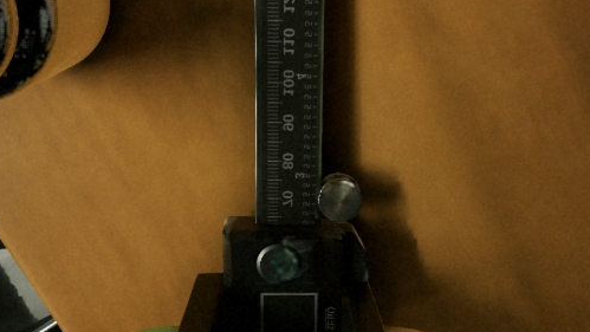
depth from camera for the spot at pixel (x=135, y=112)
18.2 cm
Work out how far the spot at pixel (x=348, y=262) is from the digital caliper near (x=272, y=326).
2.6 cm
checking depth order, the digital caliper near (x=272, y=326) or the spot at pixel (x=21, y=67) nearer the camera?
the spot at pixel (x=21, y=67)
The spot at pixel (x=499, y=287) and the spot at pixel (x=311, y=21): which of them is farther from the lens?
the spot at pixel (x=499, y=287)
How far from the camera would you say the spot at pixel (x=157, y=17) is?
17.4 cm
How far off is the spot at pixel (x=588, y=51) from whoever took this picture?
17.8 cm
